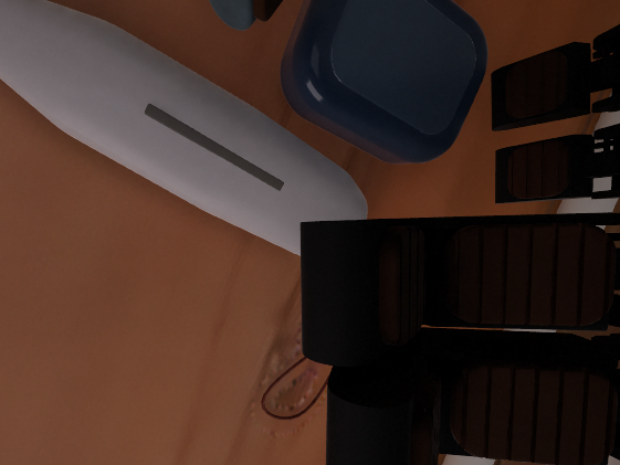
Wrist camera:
Q: How far into the scene is the small dark blue case seen at (384,61), counting from the camera (cm)? Number only.
A: 10.4
Q: How far off is the spot at (574,106) from whoever took this picture (cm)? Number only.
A: 11.6
Q: Which is more close to camera, the spot at (121,155) or the spot at (584,74)?
A: spot at (121,155)
Q: Not the pixel distance, the real one: how far is the small dark blue case seen at (384,61) from the white thermometer seen at (118,95) (cm)? Number only.
A: 7.5
Q: Which one's further back, the spot at (618,411) or the spot at (226,189)?
A: spot at (226,189)
Q: Check whether the distance from the camera to the white thermometer seen at (118,95) is below 4 centimetres. Yes or no?
A: no
Q: How far into the scene is the spot at (542,166), counting from the camera (cm)? Number only.
A: 12.0
Q: the camera and the spot at (242,152) less than 20 centimetres apart? Yes or no?
A: yes
